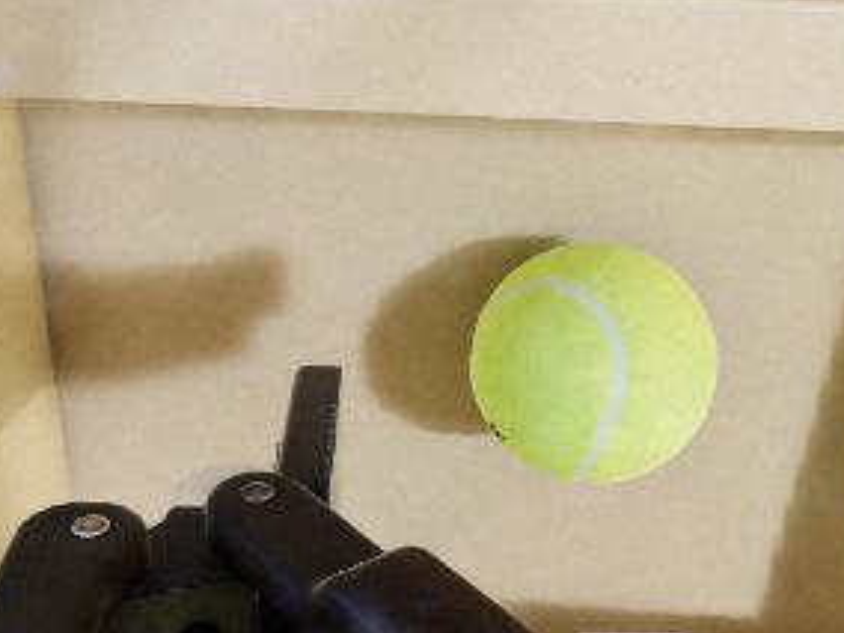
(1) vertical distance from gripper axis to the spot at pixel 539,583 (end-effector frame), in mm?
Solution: 151 millimeters down.
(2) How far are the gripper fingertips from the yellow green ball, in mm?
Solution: 91 millimeters.
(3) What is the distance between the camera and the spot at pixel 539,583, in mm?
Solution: 374 millimeters.
